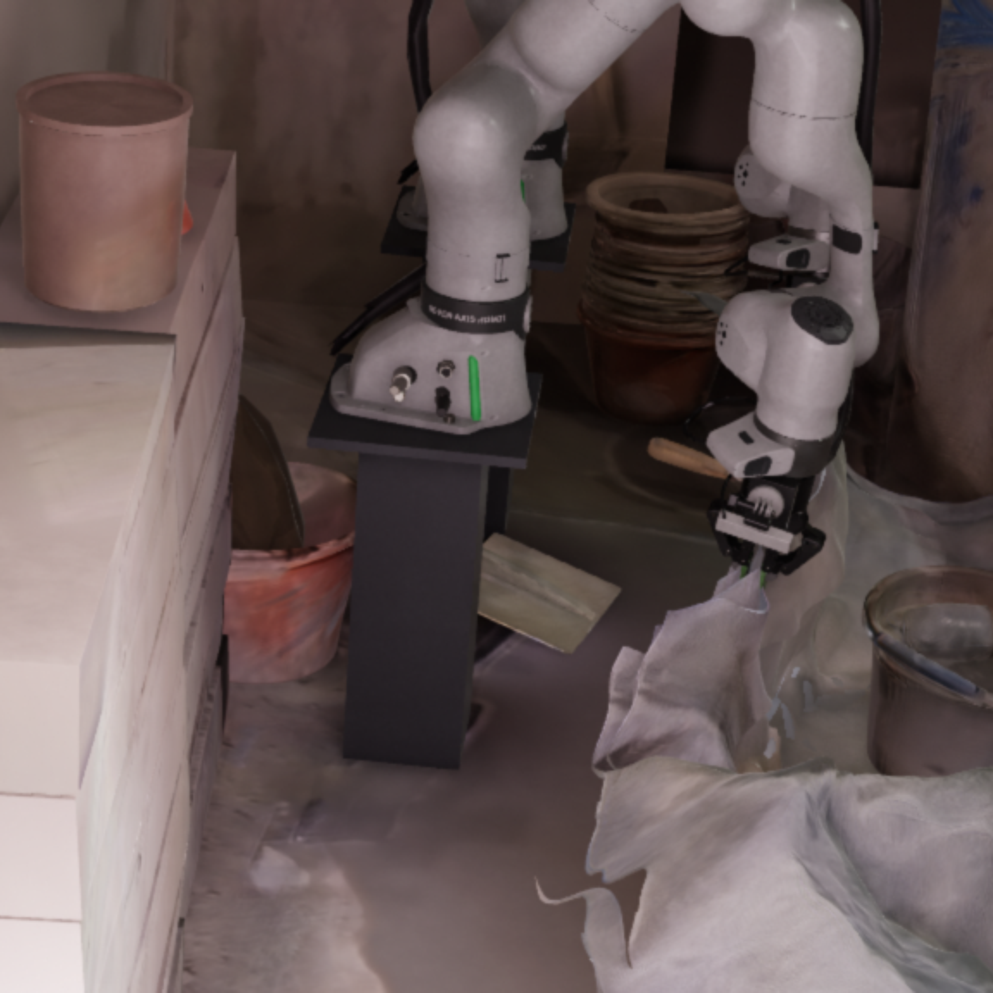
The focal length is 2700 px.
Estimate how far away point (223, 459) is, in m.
2.899
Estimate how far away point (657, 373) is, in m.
4.032
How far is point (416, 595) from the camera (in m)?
3.035
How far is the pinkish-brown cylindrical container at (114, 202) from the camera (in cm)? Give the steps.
Real size ~ 14.5 cm
Edges: (20, 192), (184, 192)
Size in the image = 184 - 20 = 164 px
Depth = focal length * real size / size in the image = 2700 * 14.5 / 164 = 238.7 cm
